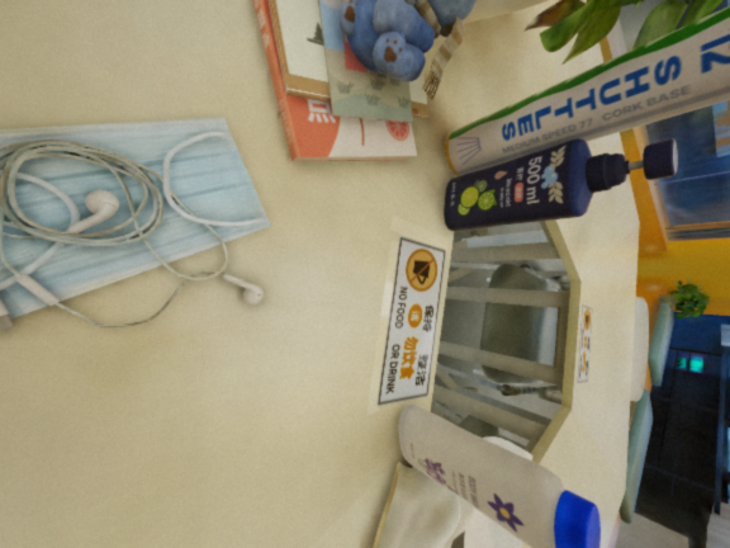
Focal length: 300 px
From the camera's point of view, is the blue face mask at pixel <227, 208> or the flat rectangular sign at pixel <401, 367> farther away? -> That's the flat rectangular sign.
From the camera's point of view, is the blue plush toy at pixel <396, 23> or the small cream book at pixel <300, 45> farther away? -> That's the small cream book.
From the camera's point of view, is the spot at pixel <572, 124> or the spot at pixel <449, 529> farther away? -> That's the spot at pixel <449, 529>.
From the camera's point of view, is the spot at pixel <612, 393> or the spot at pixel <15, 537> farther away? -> That's the spot at pixel <612, 393>.
